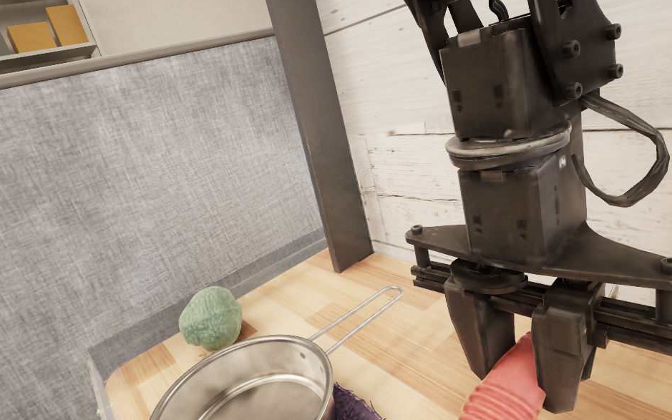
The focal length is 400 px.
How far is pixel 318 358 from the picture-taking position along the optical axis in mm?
226

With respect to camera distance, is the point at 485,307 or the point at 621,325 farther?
the point at 485,307

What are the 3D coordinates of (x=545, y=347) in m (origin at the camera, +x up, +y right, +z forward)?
(-0.050, 0.076, 0.148)

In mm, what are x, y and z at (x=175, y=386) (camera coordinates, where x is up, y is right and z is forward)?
(-101, -91, 229)

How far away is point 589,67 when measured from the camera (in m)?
0.124

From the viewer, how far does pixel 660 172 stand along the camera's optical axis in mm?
122

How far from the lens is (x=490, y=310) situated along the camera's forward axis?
170mm

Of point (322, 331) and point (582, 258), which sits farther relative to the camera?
point (322, 331)

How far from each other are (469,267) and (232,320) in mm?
203

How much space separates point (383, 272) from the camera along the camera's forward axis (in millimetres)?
366

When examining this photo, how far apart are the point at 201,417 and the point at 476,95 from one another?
231mm

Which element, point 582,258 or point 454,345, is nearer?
point 582,258

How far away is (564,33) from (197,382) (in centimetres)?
24.6

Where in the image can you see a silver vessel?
[258,396]

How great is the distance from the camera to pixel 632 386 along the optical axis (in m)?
0.203

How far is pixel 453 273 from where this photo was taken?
16.5 cm

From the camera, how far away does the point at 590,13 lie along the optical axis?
0.120m
